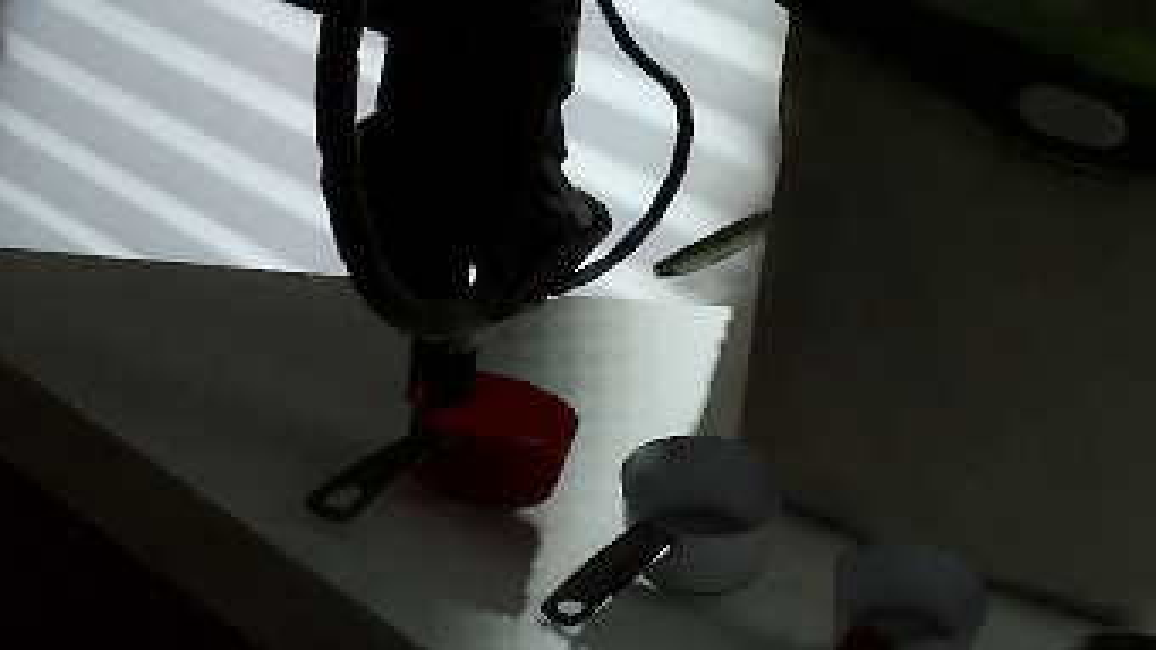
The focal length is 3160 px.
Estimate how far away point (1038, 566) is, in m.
1.287
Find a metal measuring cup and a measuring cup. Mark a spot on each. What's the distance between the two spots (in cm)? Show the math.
Metal measuring cup: pixel (691, 529), depth ≈ 118.8 cm
Measuring cup: pixel (487, 471), depth ≈ 116.7 cm
Gap in the image plane ≈ 7.7 cm
Depth gap = 118.8 − 116.7 = 2.1 cm
Straight-line distance = √(gap in the image plane² + depth gap²) = √(7.7² + 2.1²) = 8.0 cm
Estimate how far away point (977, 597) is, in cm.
113.7
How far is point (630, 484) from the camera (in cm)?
116.9
